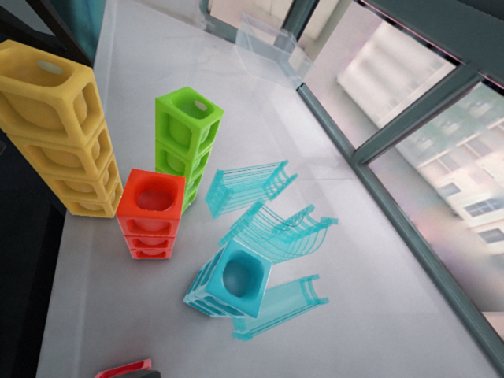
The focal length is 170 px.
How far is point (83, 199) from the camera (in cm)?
19.3
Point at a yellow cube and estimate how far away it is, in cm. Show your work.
Pixel: (37, 77)
Edges: (40, 140), (56, 56)
Size in pixels = √((56 − 40)² + (140 − 56)²) = 86 px
Actual size ≈ 6.0 cm
Depth = focal length × actual size ÷ size in pixels = 170 × 6.0 ÷ 86 = 11.9 cm
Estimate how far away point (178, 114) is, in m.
0.142
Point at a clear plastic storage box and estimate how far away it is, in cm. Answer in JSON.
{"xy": [258, 40], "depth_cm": 61.2}
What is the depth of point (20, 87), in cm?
9.9
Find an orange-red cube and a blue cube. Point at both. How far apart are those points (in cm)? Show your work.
Orange-red cube: at (143, 220), depth ≈ 14.4 cm
Blue cube: at (221, 283), depth ≈ 12.9 cm
Gap across the image ≈ 8.0 cm
Depth gap = 14.4 − 12.9 = 1.5 cm
Distance = √(gap across the image² + depth gap²) = √(8.0² + 1.5²) = 8.1 cm
